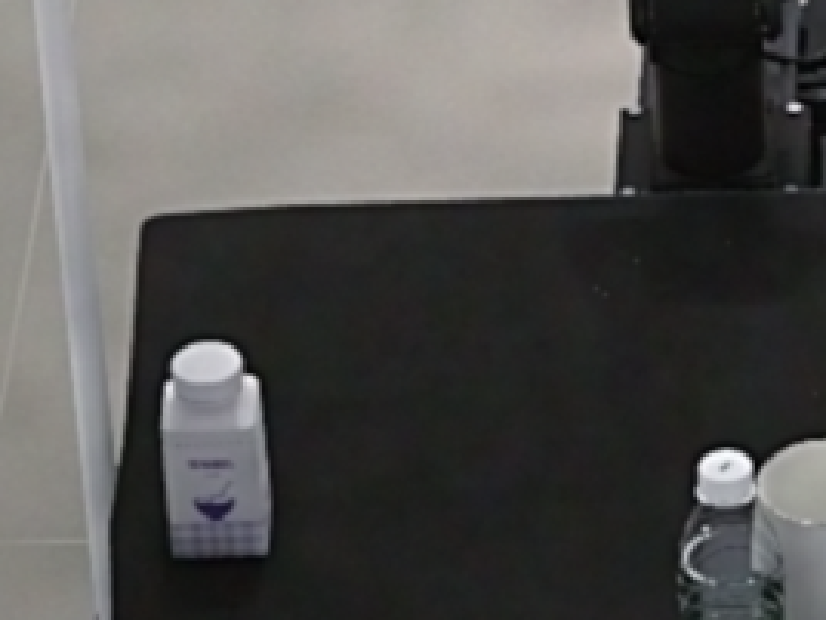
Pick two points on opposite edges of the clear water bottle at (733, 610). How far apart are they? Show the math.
Real size ≈ 5.9 cm
Opposite edges: (681, 613), (785, 609)
Size in the image = sqrt((785 - 681)^2 + (613 - 609)^2) = 104 px
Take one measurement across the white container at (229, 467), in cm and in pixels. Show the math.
Real size ≈ 6.0 cm
Opposite edges: (167, 472), (267, 464)
Size in the image = sqrt((267 - 167)^2 + (472 - 464)^2) = 100 px
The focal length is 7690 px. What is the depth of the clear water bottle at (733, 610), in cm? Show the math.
Depth = focal length * real size / size in the image = 7690 * 5.9 / 104 = 436.3 cm
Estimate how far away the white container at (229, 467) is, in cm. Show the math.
Depth = focal length * real size / size in the image = 7690 * 6.0 / 100 = 461.4 cm
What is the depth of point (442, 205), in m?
4.866
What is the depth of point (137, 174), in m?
6.216
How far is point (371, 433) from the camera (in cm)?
466.6
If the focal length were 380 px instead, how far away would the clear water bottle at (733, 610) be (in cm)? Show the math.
Depth = focal length * real size / size in the image = 380 * 5.9 / 104 = 21.6 cm
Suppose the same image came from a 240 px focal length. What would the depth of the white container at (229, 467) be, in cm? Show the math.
Depth = focal length * real size / size in the image = 240 * 6.0 / 100 = 14.4 cm
